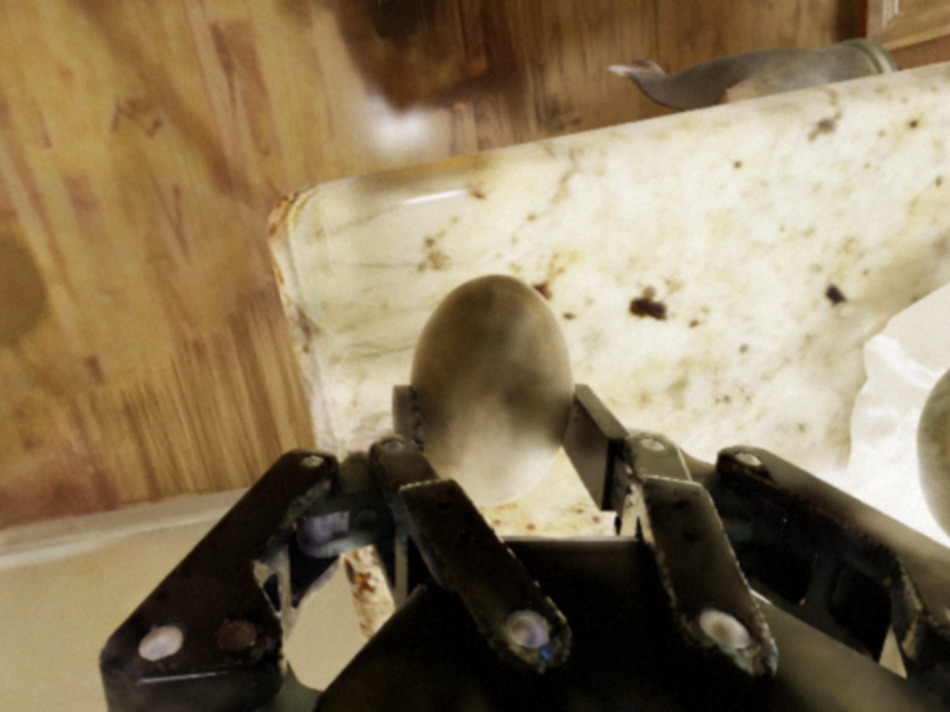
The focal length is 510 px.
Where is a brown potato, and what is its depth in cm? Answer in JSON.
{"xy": [500, 401], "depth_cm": 13.6}
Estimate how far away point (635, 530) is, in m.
0.099
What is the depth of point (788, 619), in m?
0.076
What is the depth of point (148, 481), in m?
1.243
